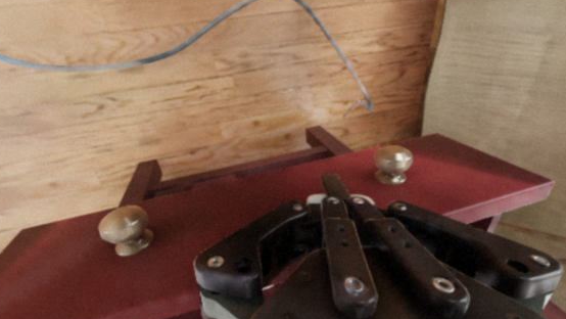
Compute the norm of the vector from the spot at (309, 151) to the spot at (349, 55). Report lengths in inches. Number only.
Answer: 10.7
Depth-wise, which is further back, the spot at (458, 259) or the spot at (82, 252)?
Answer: spot at (82, 252)
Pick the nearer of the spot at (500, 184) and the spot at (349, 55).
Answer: spot at (500, 184)
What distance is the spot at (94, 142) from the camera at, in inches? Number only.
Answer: 21.4
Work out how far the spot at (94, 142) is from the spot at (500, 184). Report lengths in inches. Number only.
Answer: 26.7
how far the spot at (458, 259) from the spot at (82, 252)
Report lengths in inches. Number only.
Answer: 8.3
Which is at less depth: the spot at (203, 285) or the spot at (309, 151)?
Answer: spot at (203, 285)
